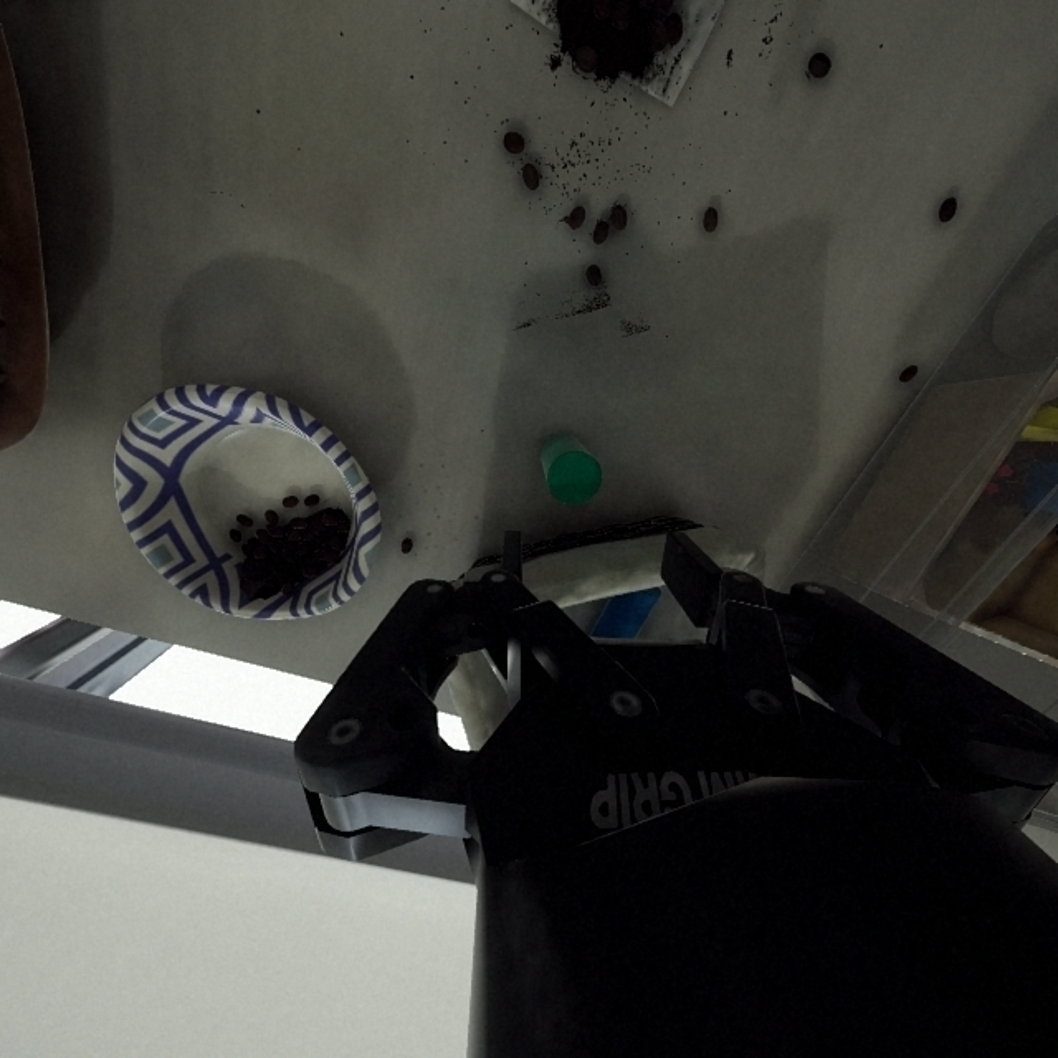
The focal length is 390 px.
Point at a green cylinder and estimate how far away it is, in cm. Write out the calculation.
Position in the image: (577, 465)
Opposite edges: (549, 488), (588, 453)
Size in pixels = sqrt((588 - 549)^2 + (488 - 453)^2) = 52 px
Actual size ≈ 2.7 cm
Depth = focal length * actual size / size in pixels = 390 * 2.7 / 52 = 20.2 cm
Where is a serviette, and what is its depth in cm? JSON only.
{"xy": [678, 66], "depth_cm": 18.9}
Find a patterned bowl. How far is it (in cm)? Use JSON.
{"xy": [187, 518], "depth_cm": 25.2}
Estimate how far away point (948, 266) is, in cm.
22.5
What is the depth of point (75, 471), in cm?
25.5
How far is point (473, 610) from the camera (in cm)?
11.2
